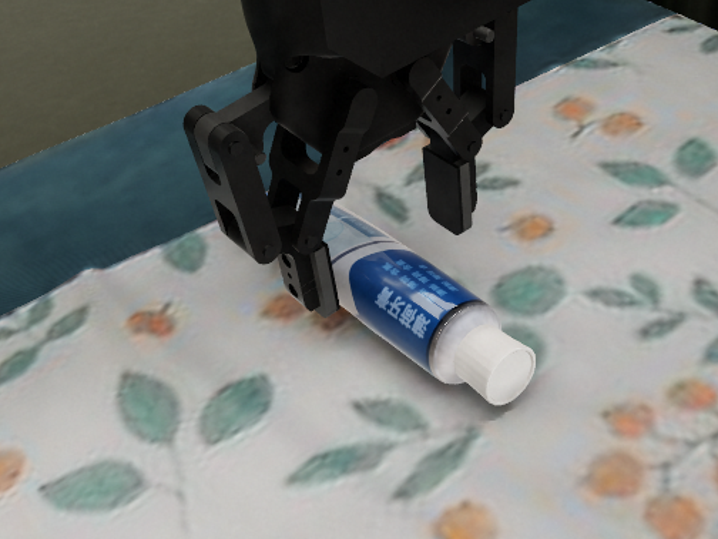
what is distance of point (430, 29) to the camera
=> 28.2 cm
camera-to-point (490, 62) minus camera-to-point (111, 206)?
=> -15.2 cm
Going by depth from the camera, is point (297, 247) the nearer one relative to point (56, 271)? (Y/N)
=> Y
